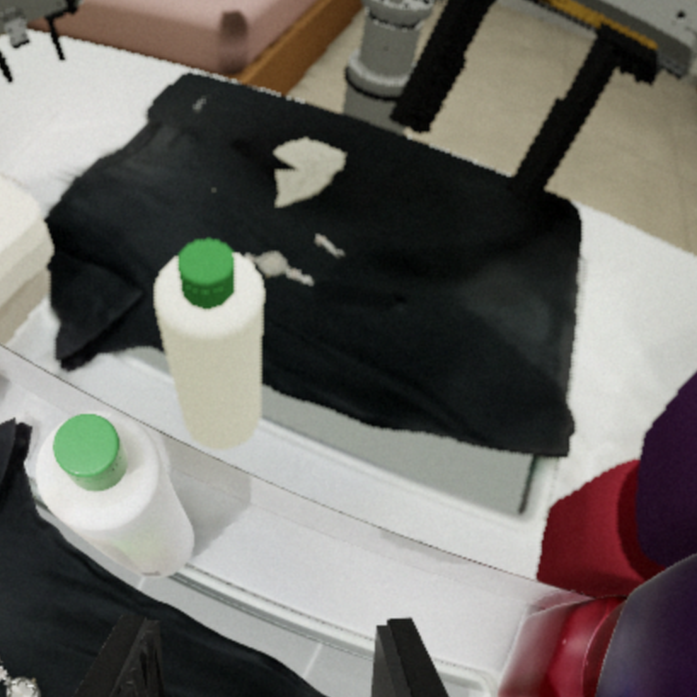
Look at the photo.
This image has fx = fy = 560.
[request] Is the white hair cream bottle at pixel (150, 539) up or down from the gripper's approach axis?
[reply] Down
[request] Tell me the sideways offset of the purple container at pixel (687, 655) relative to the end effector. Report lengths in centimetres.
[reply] Right by 17.0 cm
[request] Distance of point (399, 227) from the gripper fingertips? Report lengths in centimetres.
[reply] Approx. 12.3 cm
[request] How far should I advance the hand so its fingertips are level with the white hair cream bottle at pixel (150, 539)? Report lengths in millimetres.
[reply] Approx. 171 mm
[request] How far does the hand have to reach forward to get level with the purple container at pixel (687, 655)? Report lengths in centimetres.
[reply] Approx. 3.1 cm
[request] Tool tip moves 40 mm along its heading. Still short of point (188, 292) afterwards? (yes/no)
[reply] Yes
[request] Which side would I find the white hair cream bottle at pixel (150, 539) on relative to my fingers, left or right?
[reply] Left
